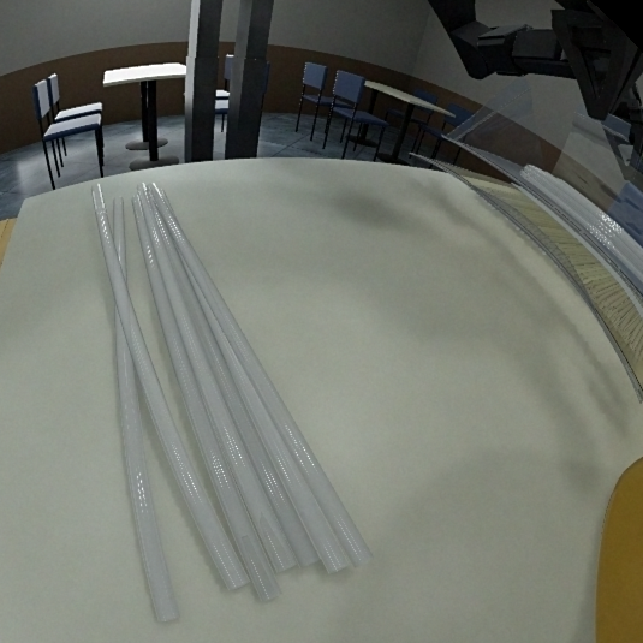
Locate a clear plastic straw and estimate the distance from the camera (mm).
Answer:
(132,335), 96 mm

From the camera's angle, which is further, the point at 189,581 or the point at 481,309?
the point at 481,309

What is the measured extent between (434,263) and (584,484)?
139mm

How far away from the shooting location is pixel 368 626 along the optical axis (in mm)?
62

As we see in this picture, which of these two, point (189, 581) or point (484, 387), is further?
point (484, 387)

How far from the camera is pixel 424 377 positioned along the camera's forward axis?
0.126m

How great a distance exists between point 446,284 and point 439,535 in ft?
0.420

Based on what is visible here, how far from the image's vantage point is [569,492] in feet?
0.349

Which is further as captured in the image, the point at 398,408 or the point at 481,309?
the point at 481,309

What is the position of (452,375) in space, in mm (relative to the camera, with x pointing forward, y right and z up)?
(131, 54, -20)

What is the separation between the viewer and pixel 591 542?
3.61 inches

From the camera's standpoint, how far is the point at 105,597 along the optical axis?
1.98 inches

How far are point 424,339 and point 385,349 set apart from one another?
0.073 feet

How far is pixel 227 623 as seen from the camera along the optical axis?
0.056 metres

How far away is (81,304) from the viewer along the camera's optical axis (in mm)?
111

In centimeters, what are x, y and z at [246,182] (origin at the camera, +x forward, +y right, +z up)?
(20.9, -4.6, 9.3)

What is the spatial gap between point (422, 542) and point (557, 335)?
0.165 metres

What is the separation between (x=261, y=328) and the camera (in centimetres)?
12.3
